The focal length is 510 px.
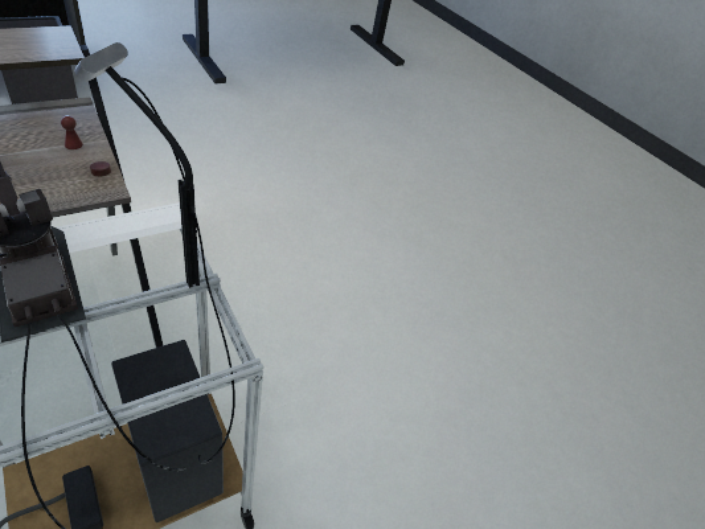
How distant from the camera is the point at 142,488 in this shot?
1164 mm

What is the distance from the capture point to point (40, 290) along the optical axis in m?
0.792

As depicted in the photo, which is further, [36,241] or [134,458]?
[134,458]

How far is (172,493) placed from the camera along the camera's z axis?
105.4cm

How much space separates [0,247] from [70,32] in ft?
2.419

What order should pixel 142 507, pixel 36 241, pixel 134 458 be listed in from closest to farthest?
pixel 36 241 → pixel 142 507 → pixel 134 458

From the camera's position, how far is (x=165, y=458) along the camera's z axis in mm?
937

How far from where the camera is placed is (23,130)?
3.801 feet

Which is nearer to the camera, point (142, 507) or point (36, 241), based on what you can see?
point (36, 241)

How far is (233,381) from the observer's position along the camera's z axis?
0.813 meters

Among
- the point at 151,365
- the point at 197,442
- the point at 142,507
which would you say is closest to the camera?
the point at 197,442

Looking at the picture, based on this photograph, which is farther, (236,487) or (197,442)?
(236,487)

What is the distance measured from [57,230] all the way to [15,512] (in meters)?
0.646

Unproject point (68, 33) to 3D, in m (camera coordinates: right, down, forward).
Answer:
(-0.735, -0.593, 1.269)

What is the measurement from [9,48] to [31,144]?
257 millimetres

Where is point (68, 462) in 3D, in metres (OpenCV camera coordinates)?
(-0.680, 0.470, 1.173)

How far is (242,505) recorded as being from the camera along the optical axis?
4.122ft

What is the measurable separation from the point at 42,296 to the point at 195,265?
0.243 m

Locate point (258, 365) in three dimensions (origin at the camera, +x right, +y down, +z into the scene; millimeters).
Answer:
(-158, 167, 832)

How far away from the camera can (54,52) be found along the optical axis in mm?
1189

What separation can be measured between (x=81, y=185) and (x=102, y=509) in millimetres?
723

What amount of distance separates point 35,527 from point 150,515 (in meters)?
0.238

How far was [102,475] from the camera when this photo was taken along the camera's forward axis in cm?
116.8
